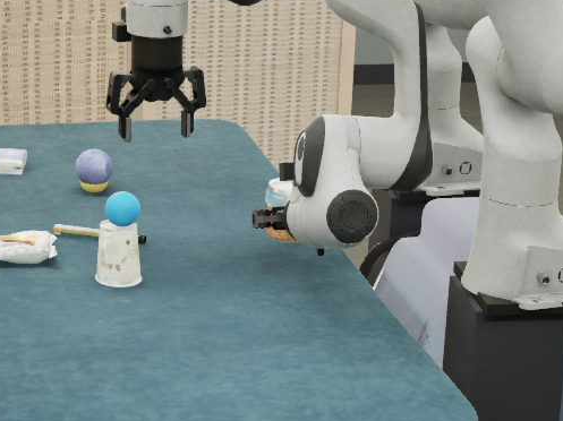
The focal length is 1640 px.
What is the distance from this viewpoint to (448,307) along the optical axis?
2.46 metres

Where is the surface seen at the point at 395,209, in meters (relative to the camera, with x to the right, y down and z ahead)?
(0.195, -0.001, 2.792)

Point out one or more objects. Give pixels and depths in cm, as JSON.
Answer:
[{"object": "white snack packet", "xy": [10, 251], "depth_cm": 239.7}, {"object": "blue ball", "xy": [117, 206], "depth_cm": 232.1}, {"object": "purple ball", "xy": [86, 171], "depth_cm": 270.8}, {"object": "white paper cup", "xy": [113, 269], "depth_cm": 233.8}]

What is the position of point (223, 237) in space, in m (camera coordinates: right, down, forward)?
(-0.090, 0.042, 2.562)

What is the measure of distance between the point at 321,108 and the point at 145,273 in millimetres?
1451

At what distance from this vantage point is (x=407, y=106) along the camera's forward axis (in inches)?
85.60

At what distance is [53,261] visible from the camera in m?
2.43

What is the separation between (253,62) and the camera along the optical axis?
145.41 inches

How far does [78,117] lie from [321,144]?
1.53m

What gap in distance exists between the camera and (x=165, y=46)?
235.7cm

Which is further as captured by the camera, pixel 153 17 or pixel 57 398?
pixel 153 17

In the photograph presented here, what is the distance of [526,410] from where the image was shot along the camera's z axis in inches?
93.97

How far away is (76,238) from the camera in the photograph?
253.0cm

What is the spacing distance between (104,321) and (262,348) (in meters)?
0.22

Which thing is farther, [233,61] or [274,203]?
[233,61]

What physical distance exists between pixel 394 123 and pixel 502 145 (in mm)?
186

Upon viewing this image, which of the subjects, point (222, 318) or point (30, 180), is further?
point (30, 180)

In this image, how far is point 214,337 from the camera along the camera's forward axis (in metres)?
2.19
